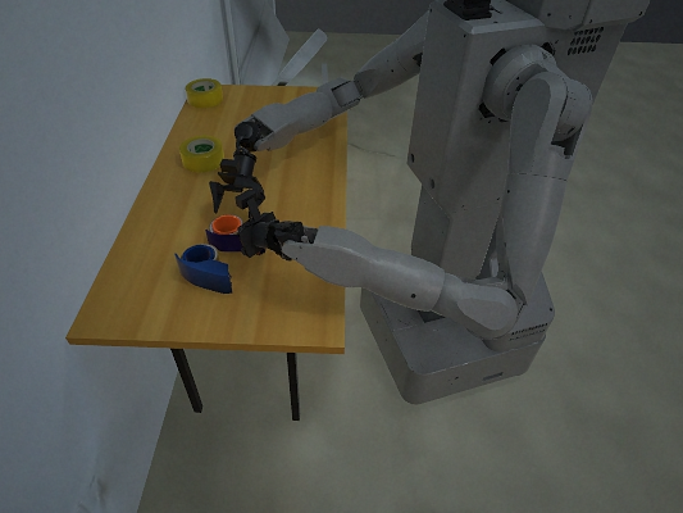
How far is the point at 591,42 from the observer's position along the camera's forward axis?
1070 mm

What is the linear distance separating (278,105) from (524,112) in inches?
26.46

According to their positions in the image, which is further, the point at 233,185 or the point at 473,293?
the point at 233,185

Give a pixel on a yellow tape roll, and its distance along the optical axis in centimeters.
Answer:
[199,150], 152.6 centimeters

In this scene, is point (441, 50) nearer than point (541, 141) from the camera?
No

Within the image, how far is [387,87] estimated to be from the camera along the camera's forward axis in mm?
1462

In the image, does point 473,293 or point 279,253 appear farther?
point 279,253

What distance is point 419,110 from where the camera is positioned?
4.016 ft

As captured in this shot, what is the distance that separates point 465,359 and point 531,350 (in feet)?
0.810

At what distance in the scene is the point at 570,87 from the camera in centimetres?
92.9

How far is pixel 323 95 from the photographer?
1.465 metres

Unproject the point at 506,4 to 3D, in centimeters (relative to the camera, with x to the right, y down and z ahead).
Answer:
(35.2, -53.7, 105.6)

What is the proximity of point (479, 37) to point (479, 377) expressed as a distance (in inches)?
43.89

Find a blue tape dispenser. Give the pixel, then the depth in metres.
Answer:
(201,257), 1.185 metres

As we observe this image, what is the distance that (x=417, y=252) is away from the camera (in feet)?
5.165

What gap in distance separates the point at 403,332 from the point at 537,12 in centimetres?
101.2

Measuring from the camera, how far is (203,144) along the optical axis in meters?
1.515

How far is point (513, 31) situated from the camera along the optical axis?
0.985 meters

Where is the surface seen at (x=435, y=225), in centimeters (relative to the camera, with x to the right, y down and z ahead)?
(26.8, -9.0, 141.2)
